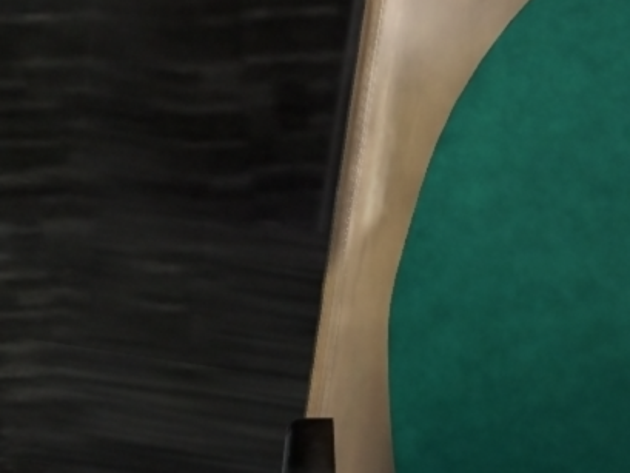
Operator: How far is the spot at pixel x=361, y=236 from where the picture was taken?
Robot: ~0.6 ft
Operator: How far does the camera sit from the spot at pixel x=484, y=432?
Robot: ~0.4 ft
Operator: Which is the more distant of the spot at pixel x=535, y=133 and the spot at pixel x=282, y=355?
Robot: The spot at pixel x=282, y=355
Operator: How far are the spot at pixel x=535, y=133 and the spot at pixel x=282, y=355 from each other?
Robot: ~3.8 ft
Operator: How far away does the spot at pixel x=131, y=384 sit from the point where this was shot?
Robot: ~4.3 ft
